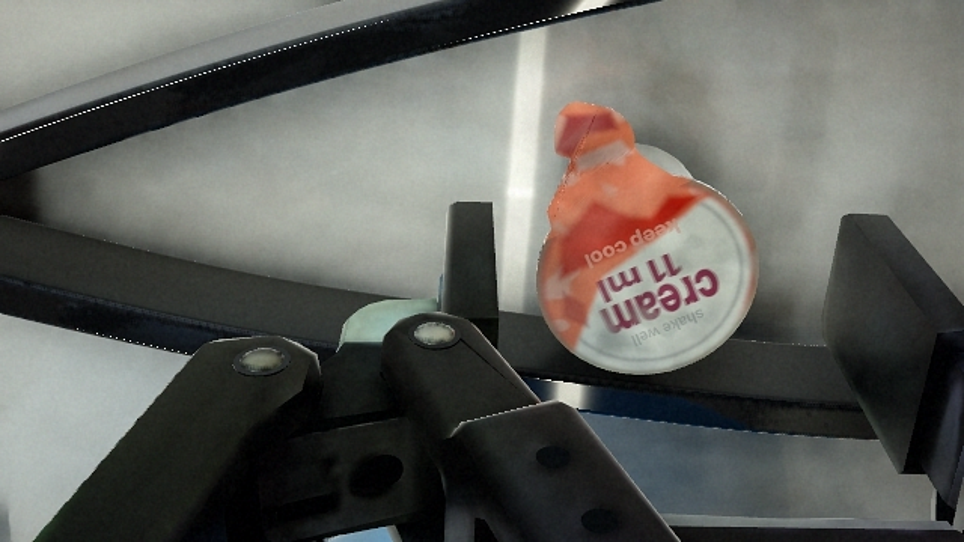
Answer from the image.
Would the gripper still be short of the spot at (89, 228) after advancing 6 cm in the direction it points? Reply YES or NO. Answer: NO.
Looking down the gripper's axis, how far ahead of the tips is the spot at (530, 208)? (Unit: centimetres) A rough figure will do. Answer: About 3 cm.
What's the left/right, up/down, in/out move that gets the jaws onto the spot at (470, 89)? (Unit: centimetres) A rough figure will do. Answer: 3 cm to the left, 2 cm up, 3 cm forward.
Looking at the image, how far left or right of the fingertips is the spot at (89, 228)? (Unit: centimetres) A rough figure will do. Answer: 10 cm to the left.
Would the tool's pointing direction hit within 4 cm of the spot at (530, 208)? Reply YES or NO. Answer: YES.
